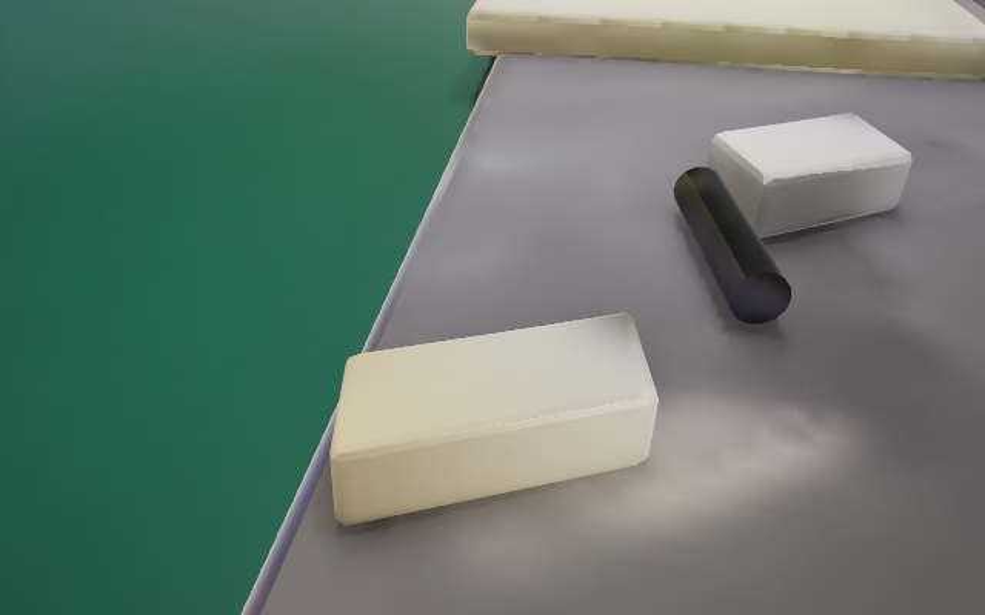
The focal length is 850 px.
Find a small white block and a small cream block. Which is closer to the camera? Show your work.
Small white block: pixel (833, 186), depth ≈ 21.7 cm
Small cream block: pixel (519, 415), depth ≈ 13.2 cm
Depths: 13.2 < 21.7
Answer: small cream block
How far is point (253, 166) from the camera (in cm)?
30.2
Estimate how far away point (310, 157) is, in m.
0.310
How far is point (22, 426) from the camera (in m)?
0.185
